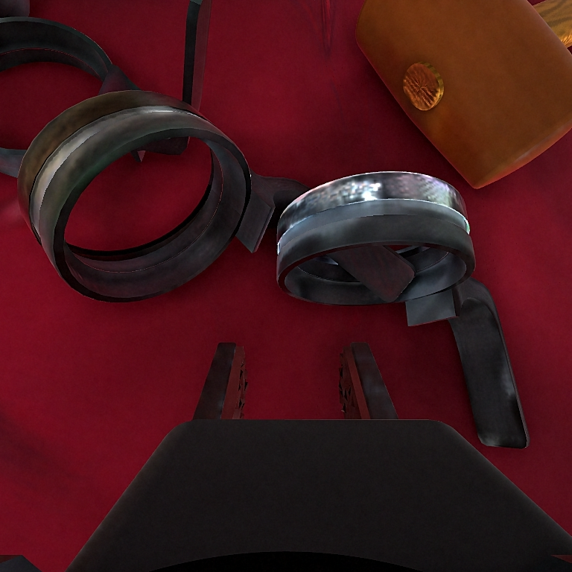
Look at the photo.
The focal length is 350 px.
1. Tell me the distance from the viewpoint to the spot at pixel <384, 317>.
(a) 36.2 cm (b) 76.7 cm (c) 17.1 cm
(c) 17.1 cm
2. Tell me the distance from the viewpoint to the spot at pixel <564, 203>.
(a) 39.0 cm (b) 11.7 cm (c) 21.4 cm (d) 6.4 cm
(c) 21.4 cm
3. Tell me the distance from the viewpoint to the spot at pixel <407, 283>.
(a) 14.8 cm (b) 22.1 cm
(a) 14.8 cm
